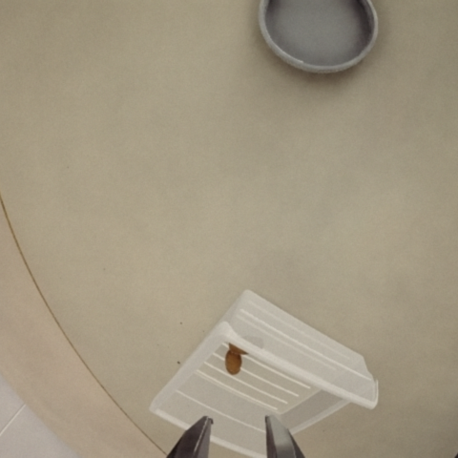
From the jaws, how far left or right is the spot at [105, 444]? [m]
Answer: 0.226 m to the left
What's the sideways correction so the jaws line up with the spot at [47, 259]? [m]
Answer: 0.149 m to the left
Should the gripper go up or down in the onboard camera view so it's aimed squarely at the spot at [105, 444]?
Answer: down
